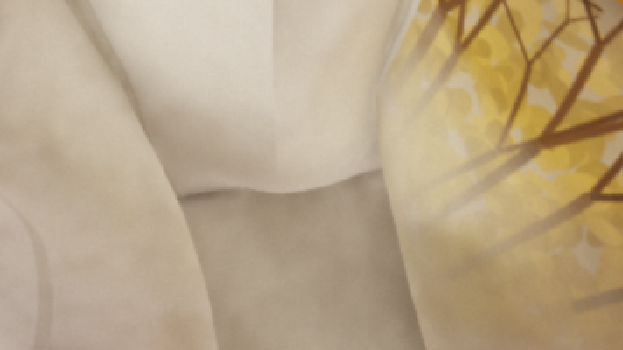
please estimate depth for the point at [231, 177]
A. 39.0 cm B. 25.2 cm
B. 25.2 cm
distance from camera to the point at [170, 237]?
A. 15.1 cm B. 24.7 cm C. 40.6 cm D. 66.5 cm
A. 15.1 cm
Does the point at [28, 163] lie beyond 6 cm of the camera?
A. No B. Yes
B. Yes
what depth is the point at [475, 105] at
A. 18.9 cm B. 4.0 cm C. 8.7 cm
A. 18.9 cm
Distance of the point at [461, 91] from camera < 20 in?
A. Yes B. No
A. Yes
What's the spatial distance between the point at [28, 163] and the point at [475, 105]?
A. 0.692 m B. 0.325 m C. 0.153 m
C. 0.153 m
